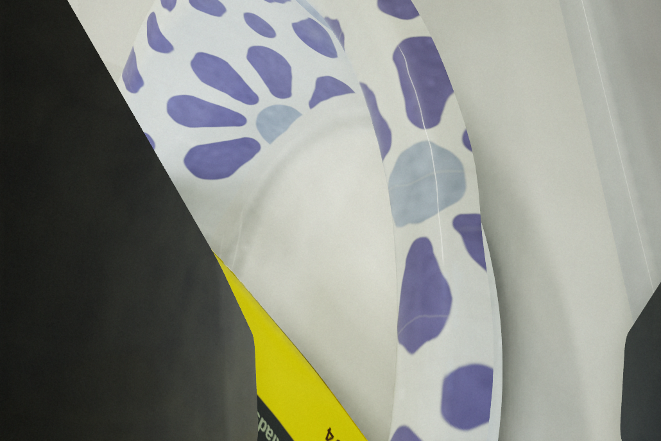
What side-to-side motion aligns the claw with pixel (411, 29) in cm? Digits only. Count right as positive. -0.3
Gripper-to-pixel (261, 59) alignment offset, please. Give it in cm. Digits only. Use signs: + is right and down. -3.2, -2.8
Along the gripper's forward direction, how far do the fingertips have left to pixel (411, 29) in cm? Digits only. 2.3
Tell me how much farther the gripper must advance to line up with pixel (261, 59). Give it in cm. Digits only. 8.7
